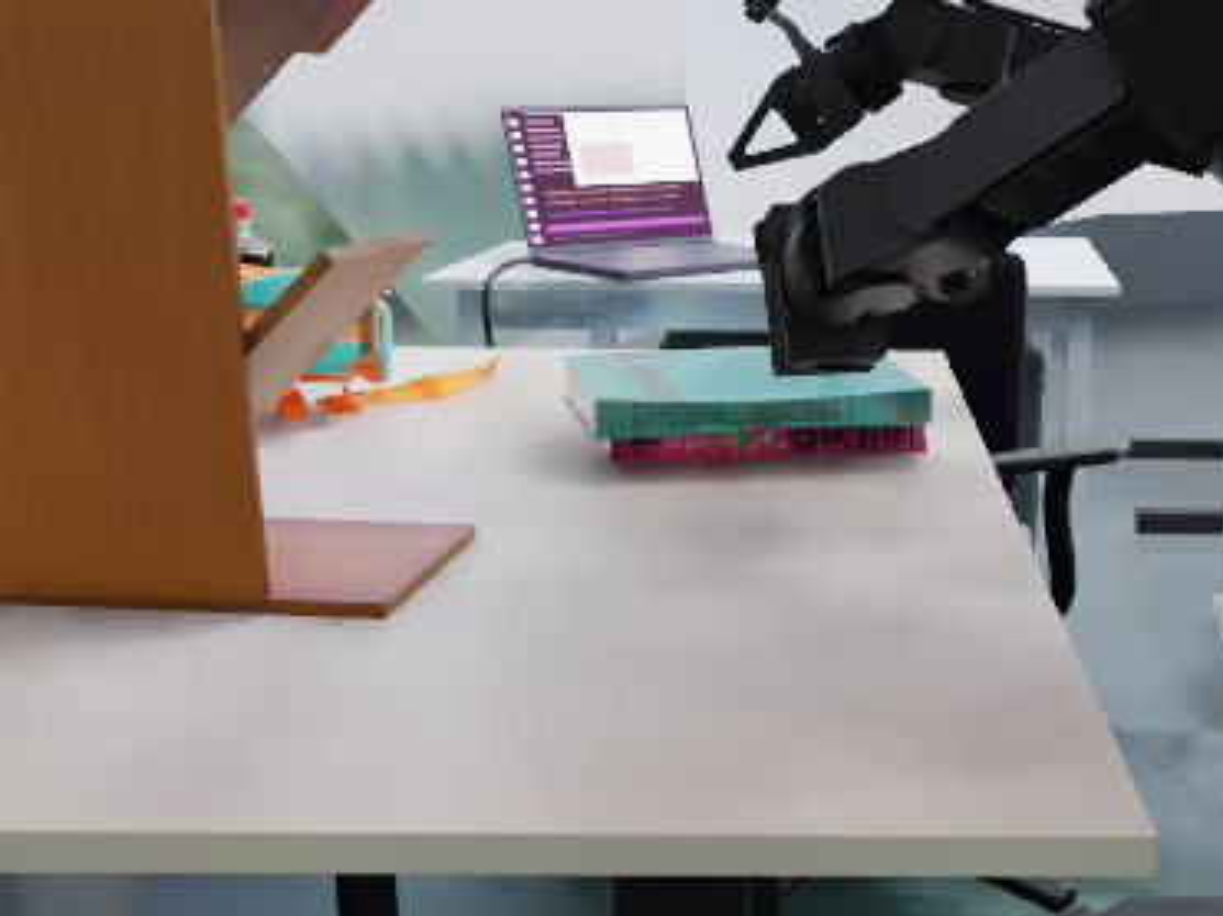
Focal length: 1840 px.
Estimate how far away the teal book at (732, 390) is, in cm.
135.9
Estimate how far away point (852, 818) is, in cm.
73.8
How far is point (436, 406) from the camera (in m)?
1.547
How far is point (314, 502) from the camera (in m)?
1.226
